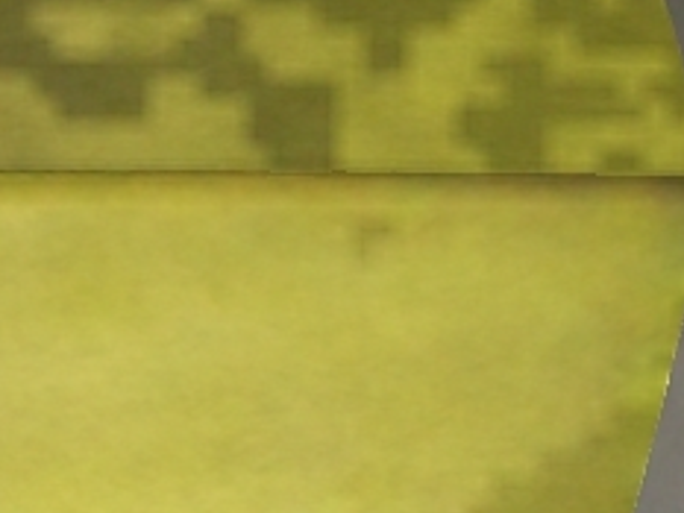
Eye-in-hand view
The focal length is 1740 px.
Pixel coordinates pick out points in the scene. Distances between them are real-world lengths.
A straight line from point (324, 444) to point (521, 51) would be 3.3 centimetres long.
Point (92, 438) has a depth from the camera of 13.1 centimetres.
The camera is separated from point (98, 417) by 12.9 centimetres.
Point (521, 51) sits 12.4 centimetres from the camera.
Point (10, 458) lies at a distance from point (98, 417) of about 0.8 centimetres.
